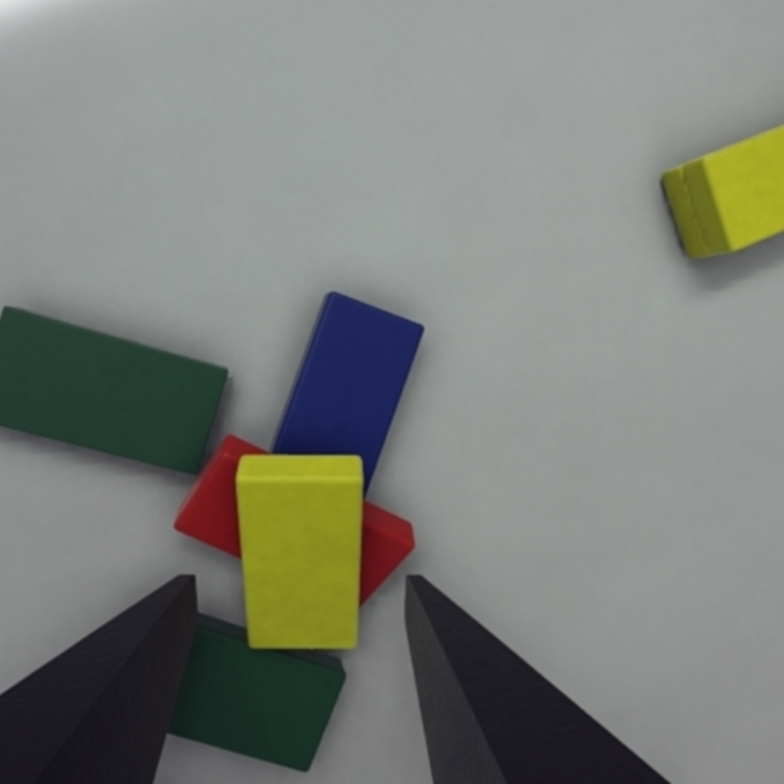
### Up or down, in the image from the gripper's camera, to point the fingers at the blue domino brick at pixel (341, 388)?
up

### The green domino brick at pixel (69, 372): nearer than 0.032 metres to the end effector's fingertips?
no

### How far left or right of the fingertips is the blue domino brick at pixel (341, 388)?
0.007 metres to the right

### Work out how far the blue domino brick at pixel (341, 388) is from the camera's viewpoint.
0.124 metres

